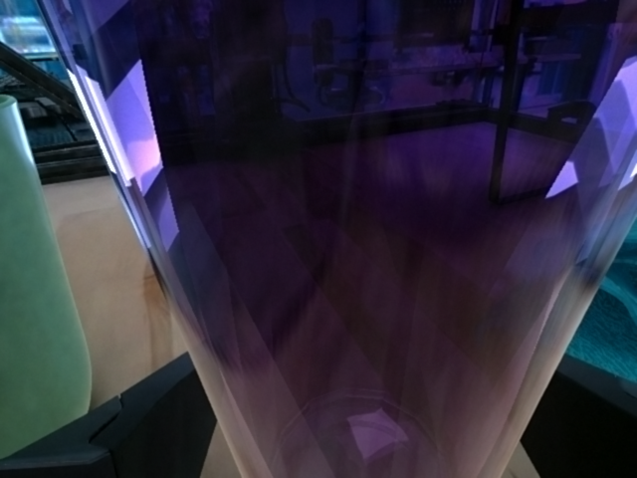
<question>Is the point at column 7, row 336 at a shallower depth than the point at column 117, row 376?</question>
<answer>Yep</answer>
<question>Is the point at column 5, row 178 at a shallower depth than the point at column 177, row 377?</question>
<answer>Nope</answer>
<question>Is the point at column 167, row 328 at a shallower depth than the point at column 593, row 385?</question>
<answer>Nope</answer>
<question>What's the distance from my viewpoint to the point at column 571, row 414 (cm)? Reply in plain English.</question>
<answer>Looks like 7.2 centimeters.</answer>
